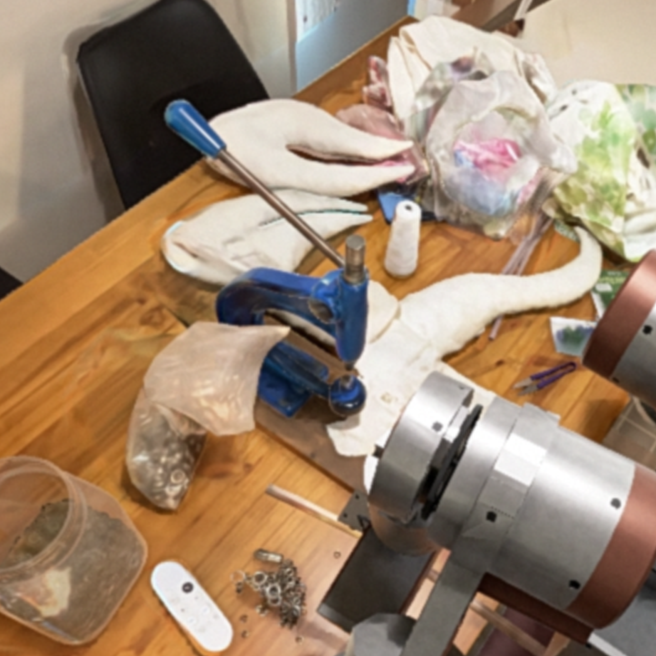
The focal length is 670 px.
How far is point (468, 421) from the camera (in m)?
0.259
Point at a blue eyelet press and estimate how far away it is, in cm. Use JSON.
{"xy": [322, 390], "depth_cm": 82.9}
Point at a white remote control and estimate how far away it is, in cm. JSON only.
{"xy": [170, 581], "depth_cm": 74.2}
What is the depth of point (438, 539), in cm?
26.2
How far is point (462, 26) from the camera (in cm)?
113.7
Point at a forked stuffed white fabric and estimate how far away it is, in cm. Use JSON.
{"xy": [264, 148], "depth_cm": 103.5}
